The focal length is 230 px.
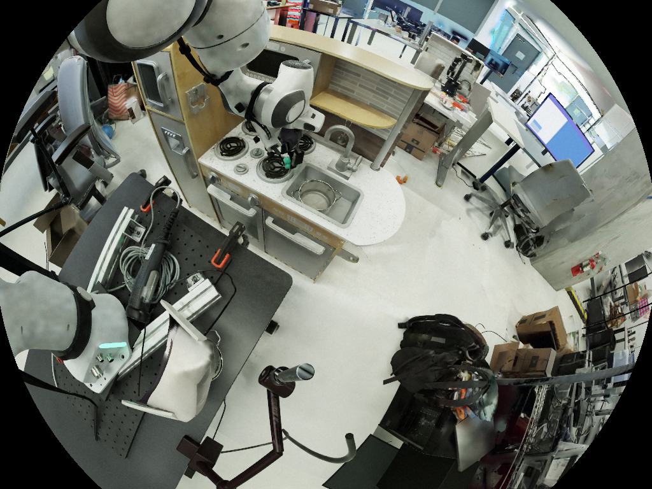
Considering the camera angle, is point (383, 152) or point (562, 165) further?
point (562, 165)

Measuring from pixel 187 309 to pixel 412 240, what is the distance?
141.3 cm

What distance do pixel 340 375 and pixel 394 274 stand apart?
2.202 feet

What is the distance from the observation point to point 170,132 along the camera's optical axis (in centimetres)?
64.1

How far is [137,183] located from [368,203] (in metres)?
0.757

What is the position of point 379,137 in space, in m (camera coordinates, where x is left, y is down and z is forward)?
(-0.201, -0.397, 0.773)

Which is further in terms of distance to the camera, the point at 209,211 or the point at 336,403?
the point at 209,211

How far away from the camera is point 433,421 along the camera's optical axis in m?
0.703

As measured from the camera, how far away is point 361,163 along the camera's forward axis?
868 millimetres

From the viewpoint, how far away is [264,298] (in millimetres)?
456

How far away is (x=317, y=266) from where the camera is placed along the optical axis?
102.1 centimetres

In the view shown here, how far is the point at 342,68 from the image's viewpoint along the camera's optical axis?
0.576 metres

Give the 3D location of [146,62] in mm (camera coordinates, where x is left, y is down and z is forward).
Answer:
(523, -532, 362)

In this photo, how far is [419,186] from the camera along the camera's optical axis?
1717mm

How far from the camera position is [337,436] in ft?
2.950

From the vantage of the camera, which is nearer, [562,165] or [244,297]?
[244,297]

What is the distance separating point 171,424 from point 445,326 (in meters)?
1.198
